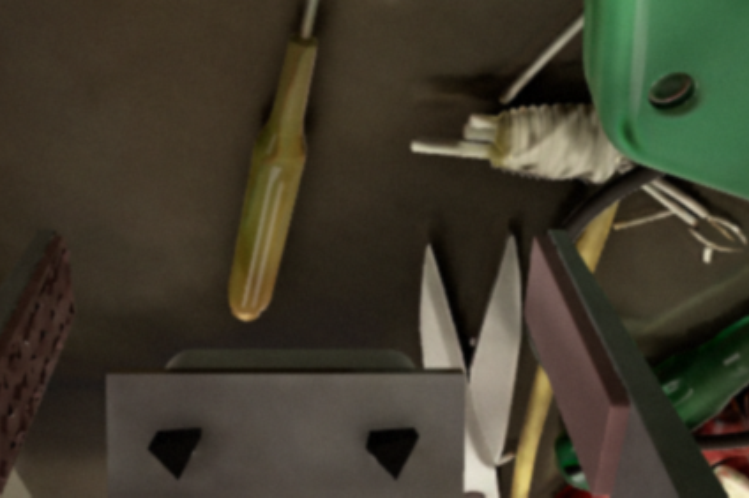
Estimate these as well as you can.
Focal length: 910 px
Sideways adjustment for the black power cord at 640,175, in mm? Return JSON. Use signs: + is right. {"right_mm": 99}
So how far away from us is the thin white rod at 536,69 in this picture, in mm? Return JSON. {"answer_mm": 262}
How far ahead of the fingertips, in the direction they point, is the black power cord at 640,175, in mm? Return JSON. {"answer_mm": 83}
The yellow rod at 536,417: how do the jaws need to move on all three axes to get there, in mm? Return JSON. Count right and down and forward as positive. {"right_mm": 90, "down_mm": 136, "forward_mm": 119}
how far do the fingers have to go forward to get to point 82,477
In mm, please. Return JSON. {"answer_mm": 131}
Give me the in-plane correction for aiming the gripper at the thin white rod at 536,69. In mm, please. Return JSON. Use signs: + is right and down. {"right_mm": 67, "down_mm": -14}
How far away along the pointing direction is point 626,264 from the gripper fingertips, in mm? Return JSON. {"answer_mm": 109}
Quick one: is point 626,264 leftward of the tool tip? Return JSON. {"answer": false}
